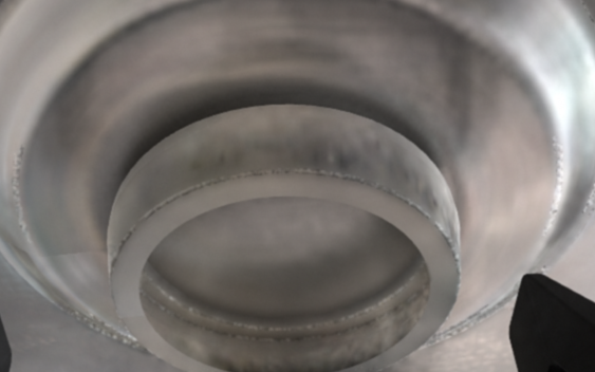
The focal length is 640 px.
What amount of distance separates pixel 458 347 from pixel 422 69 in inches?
3.67

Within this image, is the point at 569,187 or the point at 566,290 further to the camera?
the point at 569,187

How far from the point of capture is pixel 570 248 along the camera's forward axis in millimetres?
147

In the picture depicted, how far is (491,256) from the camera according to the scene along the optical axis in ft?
0.448

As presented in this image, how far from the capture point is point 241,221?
127 millimetres

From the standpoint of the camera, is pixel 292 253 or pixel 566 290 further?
pixel 292 253

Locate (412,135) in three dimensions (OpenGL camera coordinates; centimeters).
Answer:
(2.0, 0.9, -11.4)

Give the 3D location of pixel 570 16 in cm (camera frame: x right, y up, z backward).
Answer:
(4.4, 2.7, -10.7)

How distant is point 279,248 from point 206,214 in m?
0.018

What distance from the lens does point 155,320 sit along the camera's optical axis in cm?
13.4

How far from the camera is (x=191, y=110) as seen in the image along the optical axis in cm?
10.8

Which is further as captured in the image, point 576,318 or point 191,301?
point 191,301

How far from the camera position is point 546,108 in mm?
112

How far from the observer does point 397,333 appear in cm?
13.7

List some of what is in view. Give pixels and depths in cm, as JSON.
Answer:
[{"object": "ring", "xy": [355, 347], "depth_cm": 14.2}]

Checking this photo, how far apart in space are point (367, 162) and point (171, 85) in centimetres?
3.4

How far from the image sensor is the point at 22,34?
102 mm

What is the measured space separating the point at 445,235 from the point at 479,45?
0.030 meters
